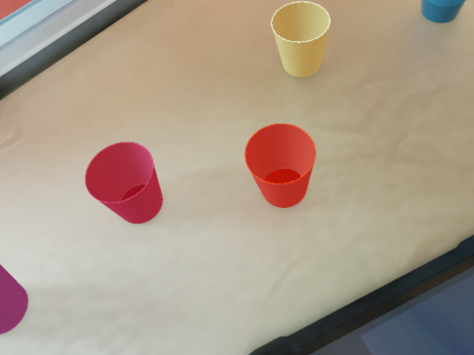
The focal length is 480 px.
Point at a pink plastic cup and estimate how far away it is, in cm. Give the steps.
Pixel: (128, 179)
Edges: (95, 155), (162, 203)
Apparent size = sqrt((162 - 95)^2 + (203 - 155)^2) = 82 px
Real size: about 10.1 cm
Distance = focal length * real size / apparent size = 480 * 10.1 / 82 = 59.1 cm
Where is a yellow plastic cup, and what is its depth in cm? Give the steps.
Pixel: (296, 36)
Edges: (289, 73), (305, 1)
Apparent size = sqrt((305 - 289)^2 + (73 - 1)^2) = 74 px
Real size: about 10.4 cm
Distance = focal length * real size / apparent size = 480 * 10.4 / 74 = 67.5 cm
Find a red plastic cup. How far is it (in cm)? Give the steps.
Pixel: (274, 163)
Edges: (265, 126), (303, 196)
Apparent size = sqrt((303 - 265)^2 + (196 - 126)^2) = 80 px
Real size: about 9.6 cm
Distance = focal length * real size / apparent size = 480 * 9.6 / 80 = 57.6 cm
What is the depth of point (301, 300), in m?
0.516
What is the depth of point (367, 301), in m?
0.493
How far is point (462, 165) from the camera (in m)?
0.586
